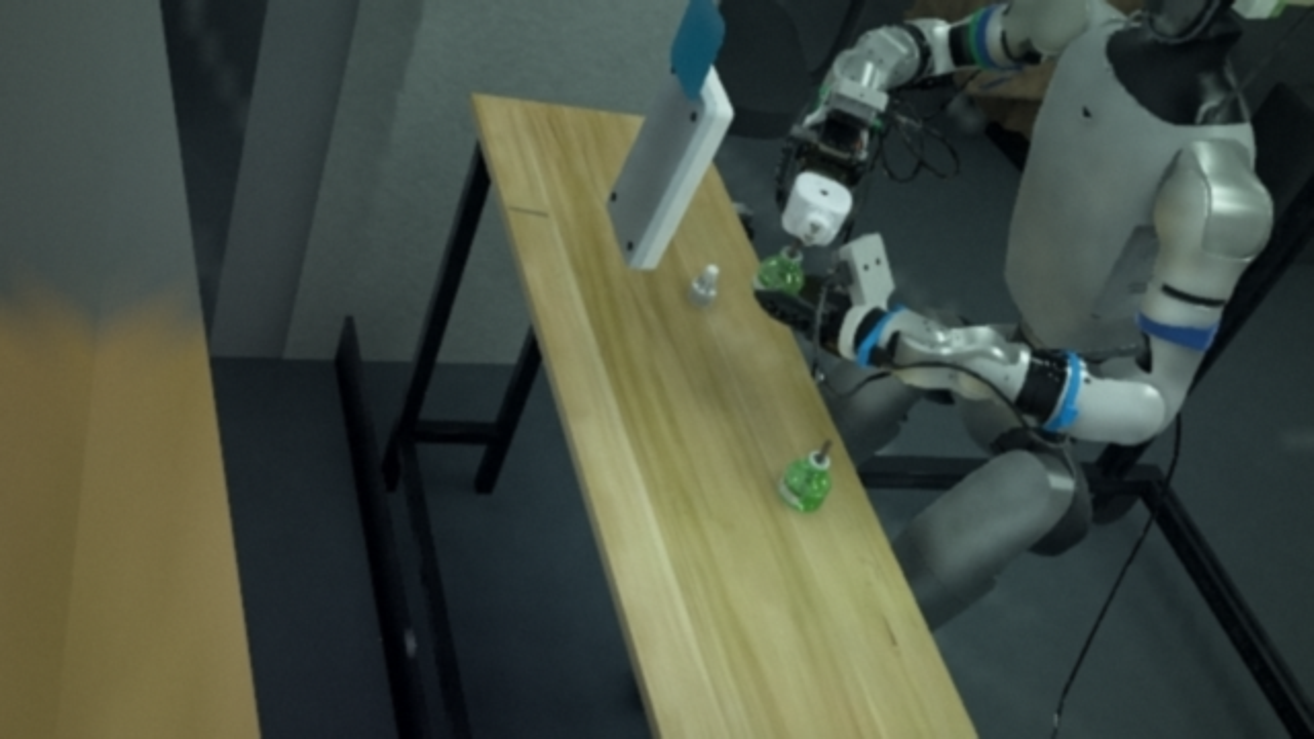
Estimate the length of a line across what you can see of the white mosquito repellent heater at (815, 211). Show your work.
Actual size: about 5.2 cm
Edge pixels: (788, 201), (841, 222)
Apparent size = sqrt((841 - 788)^2 + (222 - 201)^2) = 57 px
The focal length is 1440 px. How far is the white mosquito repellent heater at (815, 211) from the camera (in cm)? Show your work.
Depth = focal length * actual size / apparent size = 1440 * 5.2 / 57 = 131.4 cm
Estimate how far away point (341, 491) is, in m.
2.09
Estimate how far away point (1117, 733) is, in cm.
224.2
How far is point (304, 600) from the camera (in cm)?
193.2
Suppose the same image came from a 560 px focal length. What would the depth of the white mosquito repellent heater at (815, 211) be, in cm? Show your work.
Depth = focal length * actual size / apparent size = 560 * 5.2 / 57 = 51.1 cm
